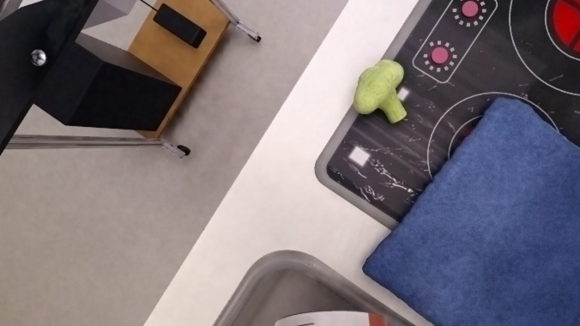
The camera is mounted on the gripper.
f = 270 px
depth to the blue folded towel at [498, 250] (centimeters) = 15
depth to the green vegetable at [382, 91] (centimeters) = 15
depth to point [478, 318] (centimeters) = 16
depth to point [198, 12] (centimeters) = 85
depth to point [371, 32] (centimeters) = 18
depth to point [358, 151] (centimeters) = 19
